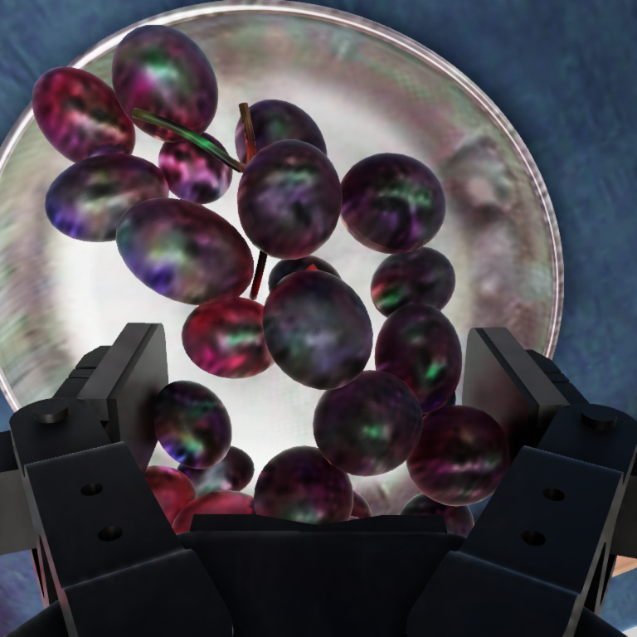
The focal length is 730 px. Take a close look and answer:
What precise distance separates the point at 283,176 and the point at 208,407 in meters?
0.052

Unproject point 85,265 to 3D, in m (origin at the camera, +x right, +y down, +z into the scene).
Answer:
(-0.058, -0.013, 0.182)

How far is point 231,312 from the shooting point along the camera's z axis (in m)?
0.117

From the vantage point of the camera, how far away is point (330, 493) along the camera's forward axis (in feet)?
0.412

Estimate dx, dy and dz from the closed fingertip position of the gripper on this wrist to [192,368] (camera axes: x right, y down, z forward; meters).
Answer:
(-0.033, 0.003, 0.038)

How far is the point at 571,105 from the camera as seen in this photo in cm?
17.0

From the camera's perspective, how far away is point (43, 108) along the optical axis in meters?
0.126

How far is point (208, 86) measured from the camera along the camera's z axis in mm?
124

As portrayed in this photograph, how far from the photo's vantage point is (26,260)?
17.7cm

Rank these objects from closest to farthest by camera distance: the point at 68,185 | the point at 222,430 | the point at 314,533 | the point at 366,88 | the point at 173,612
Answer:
the point at 173,612, the point at 314,533, the point at 68,185, the point at 222,430, the point at 366,88

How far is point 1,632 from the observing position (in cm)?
22.6

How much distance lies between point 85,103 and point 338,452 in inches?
2.89

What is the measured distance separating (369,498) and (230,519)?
0.376 feet

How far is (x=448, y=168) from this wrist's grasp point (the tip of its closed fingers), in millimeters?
57

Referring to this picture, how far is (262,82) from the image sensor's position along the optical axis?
0.165 meters

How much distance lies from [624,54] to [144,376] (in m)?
0.127

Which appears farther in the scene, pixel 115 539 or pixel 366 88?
pixel 366 88

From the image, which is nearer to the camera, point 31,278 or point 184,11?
point 184,11

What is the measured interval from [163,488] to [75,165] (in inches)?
2.42

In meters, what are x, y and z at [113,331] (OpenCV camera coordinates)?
(-0.053, 0.003, 0.189)

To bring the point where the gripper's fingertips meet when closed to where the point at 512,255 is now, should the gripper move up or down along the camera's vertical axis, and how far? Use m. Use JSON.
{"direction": "up", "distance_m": 0.025}

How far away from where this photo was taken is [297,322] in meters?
0.110

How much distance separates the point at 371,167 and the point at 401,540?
0.206ft

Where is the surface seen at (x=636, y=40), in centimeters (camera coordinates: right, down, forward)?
(7.2, -6.3, 16.5)

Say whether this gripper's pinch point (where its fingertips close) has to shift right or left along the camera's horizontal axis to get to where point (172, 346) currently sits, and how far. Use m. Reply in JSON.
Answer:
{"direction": "left", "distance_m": 0.038}

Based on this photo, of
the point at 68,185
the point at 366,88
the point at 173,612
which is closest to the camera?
the point at 173,612

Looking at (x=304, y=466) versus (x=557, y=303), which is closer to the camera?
(x=304, y=466)
